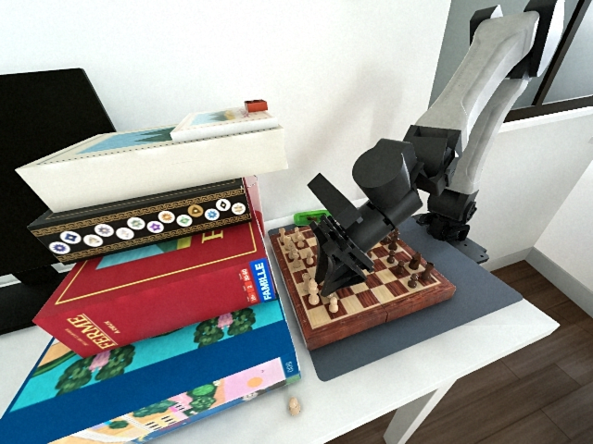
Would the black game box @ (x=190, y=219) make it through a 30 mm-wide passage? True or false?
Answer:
False.
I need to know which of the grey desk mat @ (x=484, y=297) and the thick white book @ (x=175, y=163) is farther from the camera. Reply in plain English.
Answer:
Depth comparison of the grey desk mat @ (x=484, y=297) and the thick white book @ (x=175, y=163): the farther is the grey desk mat.
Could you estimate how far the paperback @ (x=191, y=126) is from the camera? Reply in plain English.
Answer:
The paperback @ (x=191, y=126) is at a depth of 237 mm.
